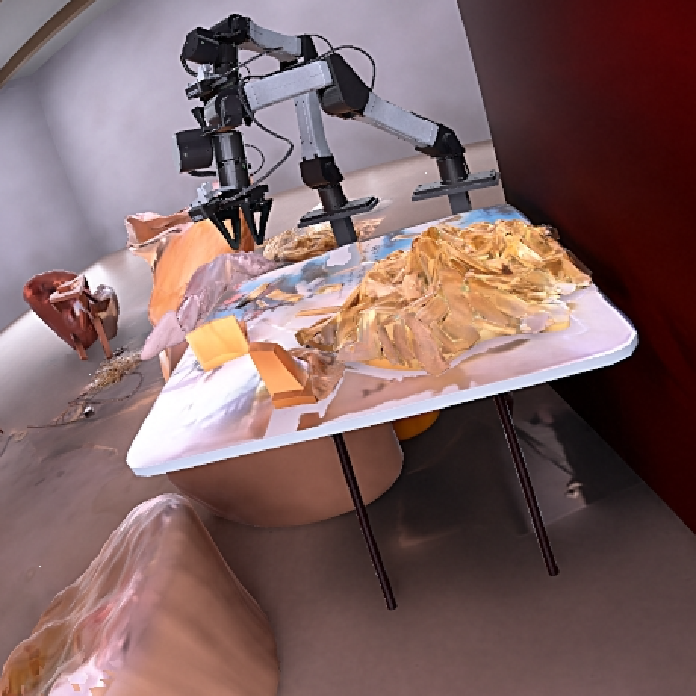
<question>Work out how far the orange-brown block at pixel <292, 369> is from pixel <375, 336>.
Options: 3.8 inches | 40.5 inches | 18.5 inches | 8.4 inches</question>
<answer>3.8 inches</answer>
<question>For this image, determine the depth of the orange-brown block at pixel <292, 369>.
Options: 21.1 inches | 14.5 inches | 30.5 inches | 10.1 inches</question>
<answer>21.1 inches</answer>
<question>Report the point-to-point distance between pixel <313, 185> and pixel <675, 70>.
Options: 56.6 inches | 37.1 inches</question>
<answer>37.1 inches</answer>
